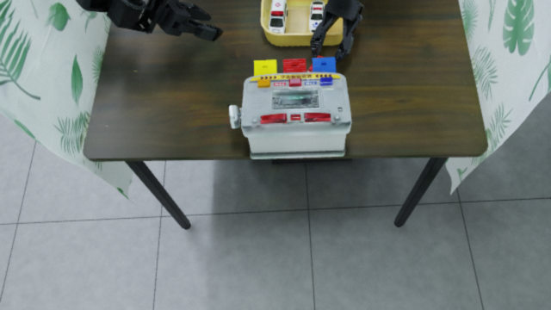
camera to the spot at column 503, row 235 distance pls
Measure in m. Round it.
1.7 m
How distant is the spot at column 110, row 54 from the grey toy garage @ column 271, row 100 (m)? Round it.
0.6 m
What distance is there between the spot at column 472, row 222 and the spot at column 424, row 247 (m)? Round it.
0.2 m
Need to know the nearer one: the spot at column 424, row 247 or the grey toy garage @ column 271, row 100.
the grey toy garage @ column 271, row 100
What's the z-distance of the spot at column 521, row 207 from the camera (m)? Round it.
1.8 m
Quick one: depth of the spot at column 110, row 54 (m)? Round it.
1.3 m
